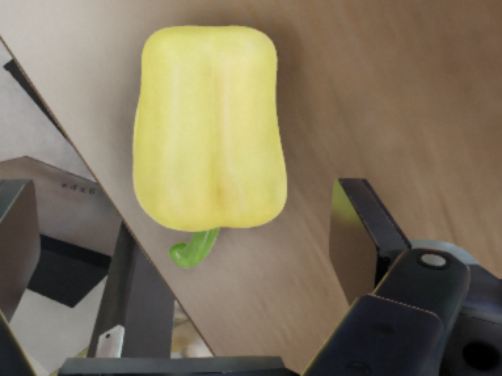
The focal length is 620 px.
Question: please estimate depth for the yellow bell pepper
Round it.
Answer: That's 17 centimeters.

Question: The yellow bell pepper — how wide is it in reality? Round it.
Answer: roughly 4 centimeters

Question: length the yellow bell pepper please
Round it.
Answer: That's around 6 centimeters.

